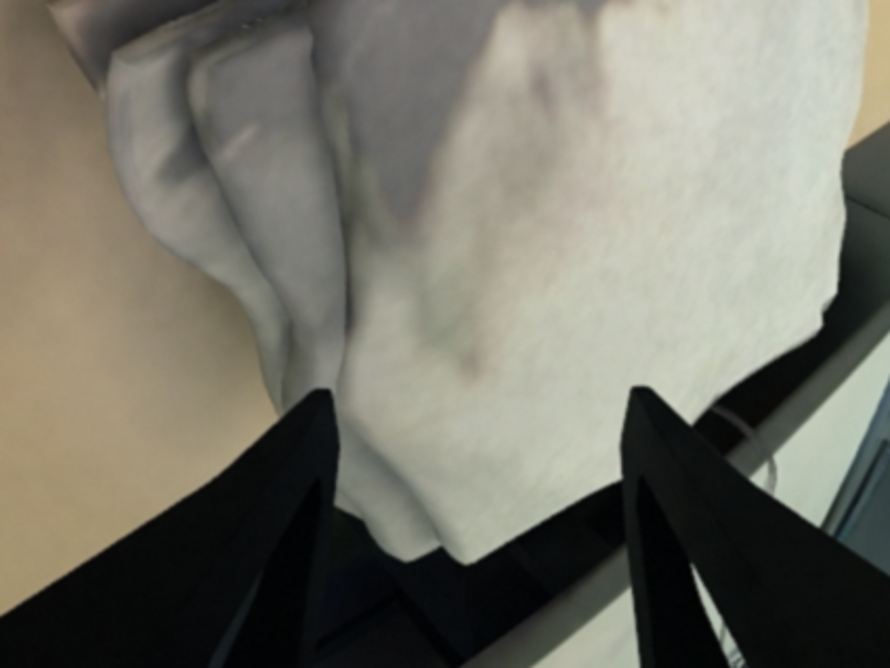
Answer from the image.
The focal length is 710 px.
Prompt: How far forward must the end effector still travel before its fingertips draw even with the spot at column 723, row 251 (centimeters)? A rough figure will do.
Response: around 7 centimetres

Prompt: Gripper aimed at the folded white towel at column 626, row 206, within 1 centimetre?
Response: no

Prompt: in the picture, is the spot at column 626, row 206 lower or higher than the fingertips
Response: higher

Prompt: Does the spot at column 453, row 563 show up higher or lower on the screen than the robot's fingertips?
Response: lower

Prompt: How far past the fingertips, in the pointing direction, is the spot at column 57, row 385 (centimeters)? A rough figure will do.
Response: around 5 centimetres

